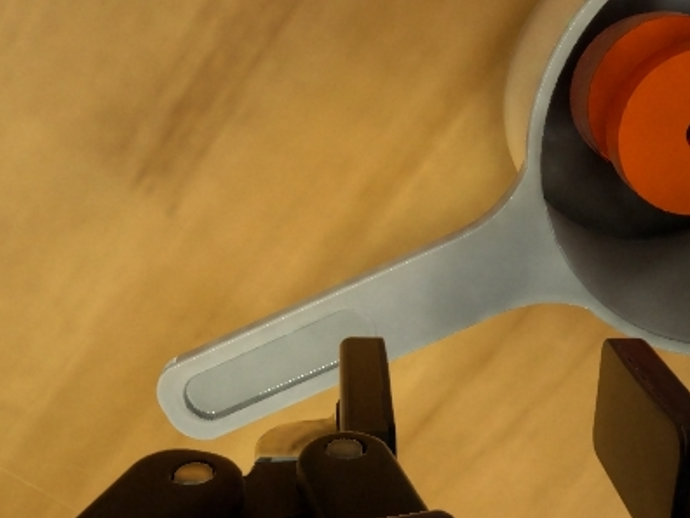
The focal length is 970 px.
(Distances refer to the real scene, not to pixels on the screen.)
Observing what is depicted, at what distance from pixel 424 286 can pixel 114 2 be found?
4.05 inches

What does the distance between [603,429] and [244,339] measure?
7.2 centimetres

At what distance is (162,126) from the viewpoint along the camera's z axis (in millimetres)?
238

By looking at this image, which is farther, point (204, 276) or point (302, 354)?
point (204, 276)

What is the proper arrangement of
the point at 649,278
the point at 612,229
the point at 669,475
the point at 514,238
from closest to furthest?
the point at 669,475 → the point at 514,238 → the point at 649,278 → the point at 612,229

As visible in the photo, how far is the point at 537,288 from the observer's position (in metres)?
0.19

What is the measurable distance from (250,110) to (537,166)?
84 millimetres

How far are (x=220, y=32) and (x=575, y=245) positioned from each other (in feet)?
0.32

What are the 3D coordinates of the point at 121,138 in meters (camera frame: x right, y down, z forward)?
(-0.055, -0.029, 0.238)

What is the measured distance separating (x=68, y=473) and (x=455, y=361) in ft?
0.37

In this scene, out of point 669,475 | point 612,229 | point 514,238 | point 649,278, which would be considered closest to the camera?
point 669,475

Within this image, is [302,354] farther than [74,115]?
No

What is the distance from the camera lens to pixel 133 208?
0.24 m

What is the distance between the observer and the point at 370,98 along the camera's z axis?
0.24 metres

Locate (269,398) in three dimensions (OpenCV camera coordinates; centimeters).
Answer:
(-1.6, 2.9, 19.8)

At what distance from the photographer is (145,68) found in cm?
23.3

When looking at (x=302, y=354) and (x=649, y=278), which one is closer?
(x=302, y=354)

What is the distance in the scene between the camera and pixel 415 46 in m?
0.23

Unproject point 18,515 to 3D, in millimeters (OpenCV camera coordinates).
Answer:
(-92, 72, 273)

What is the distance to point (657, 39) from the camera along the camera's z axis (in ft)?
0.69

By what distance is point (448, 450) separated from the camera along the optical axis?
268 millimetres

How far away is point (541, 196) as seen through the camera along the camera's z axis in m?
0.18

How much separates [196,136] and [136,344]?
0.06m
